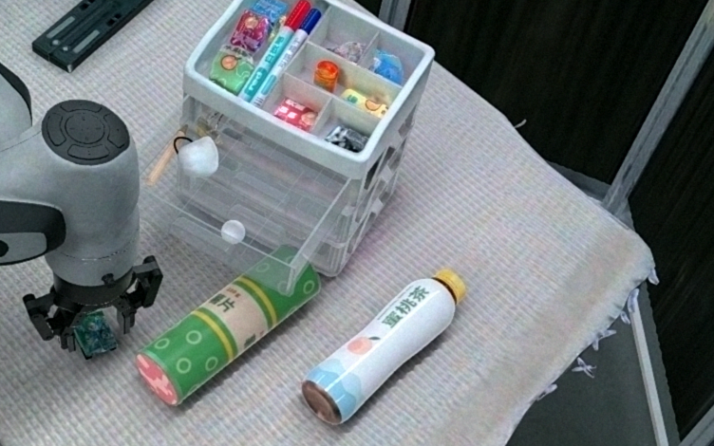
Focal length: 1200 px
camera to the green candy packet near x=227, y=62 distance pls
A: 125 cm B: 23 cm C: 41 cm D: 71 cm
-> A: 125 cm
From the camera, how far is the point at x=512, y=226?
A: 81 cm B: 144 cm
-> B: 144 cm
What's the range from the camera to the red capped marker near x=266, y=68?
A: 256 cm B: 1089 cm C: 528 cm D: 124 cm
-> D: 124 cm
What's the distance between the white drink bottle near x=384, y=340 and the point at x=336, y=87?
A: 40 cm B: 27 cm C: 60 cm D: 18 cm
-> B: 27 cm
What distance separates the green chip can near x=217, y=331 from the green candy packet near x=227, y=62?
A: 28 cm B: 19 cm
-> A: 28 cm
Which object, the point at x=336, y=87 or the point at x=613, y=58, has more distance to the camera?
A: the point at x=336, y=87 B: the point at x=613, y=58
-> B: the point at x=613, y=58
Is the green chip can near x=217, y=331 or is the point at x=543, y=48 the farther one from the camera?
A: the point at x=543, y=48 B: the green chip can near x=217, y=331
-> A: the point at x=543, y=48
